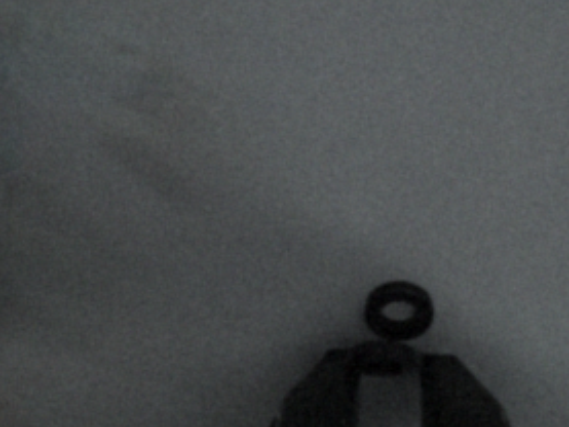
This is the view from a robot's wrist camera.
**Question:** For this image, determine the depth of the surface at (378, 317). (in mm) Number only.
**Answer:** 114

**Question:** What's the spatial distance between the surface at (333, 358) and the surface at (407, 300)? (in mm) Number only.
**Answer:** 13

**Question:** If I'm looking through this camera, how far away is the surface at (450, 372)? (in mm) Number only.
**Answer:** 108

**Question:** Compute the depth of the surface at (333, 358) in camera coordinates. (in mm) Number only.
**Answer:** 114

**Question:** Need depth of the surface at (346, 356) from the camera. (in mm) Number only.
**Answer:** 115

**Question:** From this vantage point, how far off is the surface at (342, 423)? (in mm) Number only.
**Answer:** 95

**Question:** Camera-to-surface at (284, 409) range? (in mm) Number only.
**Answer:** 99

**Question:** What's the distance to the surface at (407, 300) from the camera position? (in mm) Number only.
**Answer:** 112

